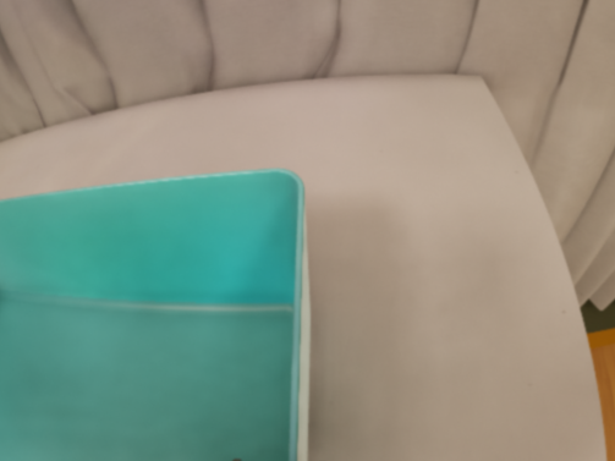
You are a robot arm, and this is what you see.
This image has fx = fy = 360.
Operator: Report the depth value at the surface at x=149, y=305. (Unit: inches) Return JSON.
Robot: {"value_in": 8.7}
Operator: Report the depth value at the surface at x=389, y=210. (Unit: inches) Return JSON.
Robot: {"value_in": 9.7}
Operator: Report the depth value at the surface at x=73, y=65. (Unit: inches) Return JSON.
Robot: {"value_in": 12.6}
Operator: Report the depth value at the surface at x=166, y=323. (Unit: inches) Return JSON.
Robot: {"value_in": 8.5}
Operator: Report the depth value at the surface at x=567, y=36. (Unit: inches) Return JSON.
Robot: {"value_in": 10.7}
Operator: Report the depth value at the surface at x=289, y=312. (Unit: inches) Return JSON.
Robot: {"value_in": 8.3}
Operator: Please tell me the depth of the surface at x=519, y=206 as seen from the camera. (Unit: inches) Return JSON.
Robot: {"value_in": 9.2}
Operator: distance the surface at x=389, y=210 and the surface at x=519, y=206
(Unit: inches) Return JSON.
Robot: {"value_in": 3.9}
